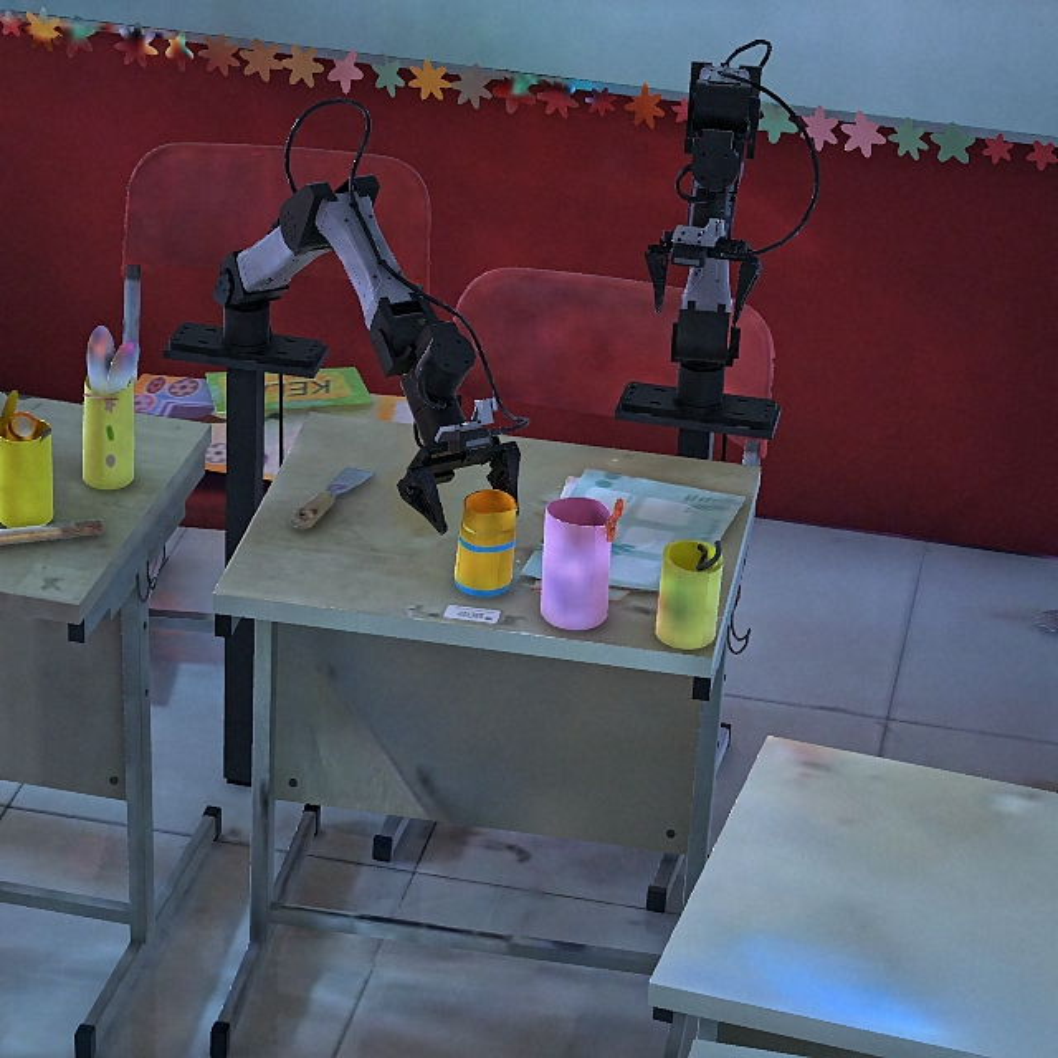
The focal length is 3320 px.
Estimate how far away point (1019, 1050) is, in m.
3.217
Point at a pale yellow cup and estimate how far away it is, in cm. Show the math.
Position in the image: (108, 404)
Opposite edges: (106, 489), (112, 337)
Size in the image = sqrt((112 - 106)^2 + (489 - 337)^2) = 152 px
Actual size ≈ 19.8 cm
Distance from the camera = focal length * actual size / size in the image = 3320 * 19.8 / 152 = 432.5 cm
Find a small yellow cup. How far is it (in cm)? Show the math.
Position in the image: (675, 617)
Opposite edges: (684, 649), (694, 540)
Size in the image = sqrt((694 - 684)^2 + (649 - 540)^2) = 109 px
Actual size ≈ 12.7 cm
Distance from the camera = focal length * actual size / size in the image = 3320 * 12.7 / 109 = 386.8 cm
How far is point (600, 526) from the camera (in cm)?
382.3
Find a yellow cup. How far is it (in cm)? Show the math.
Position in the image: (488, 519)
Opposite edges: (481, 596), (490, 489)
Size in the image = sqrt((490 - 481)^2 + (596 - 489)^2) = 107 px
Actual size ≈ 12.7 cm
Distance from the camera = focal length * actual size / size in the image = 3320 * 12.7 / 107 = 394.1 cm
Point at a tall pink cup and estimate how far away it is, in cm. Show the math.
Position in the image: (572, 536)
Opposite edges: (578, 629), (585, 497)
Size in the image = sqrt((585 - 578)^2 + (629 - 497)^2) = 132 px
Actual size ≈ 15.4 cm
Distance from the camera = focal length * actual size / size in the image = 3320 * 15.4 / 132 = 387.3 cm
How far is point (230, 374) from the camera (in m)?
4.485
